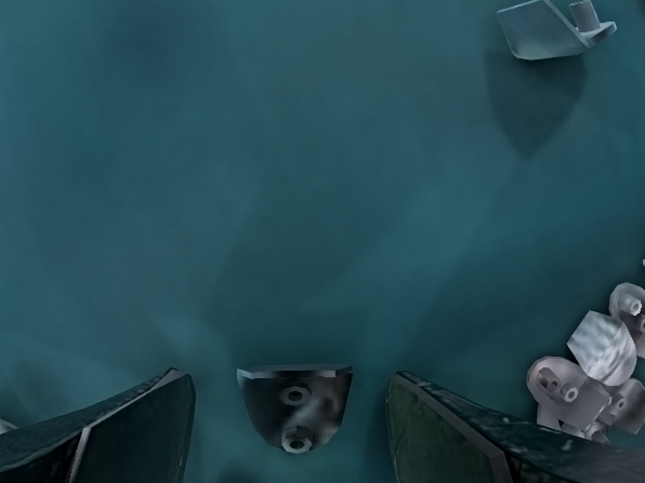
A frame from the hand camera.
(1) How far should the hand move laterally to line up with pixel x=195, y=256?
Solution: 2.2 cm to the left.
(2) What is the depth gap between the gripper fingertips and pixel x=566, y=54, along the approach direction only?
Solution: 2.1 cm.
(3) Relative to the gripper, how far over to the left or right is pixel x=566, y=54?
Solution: 6.1 cm to the right.
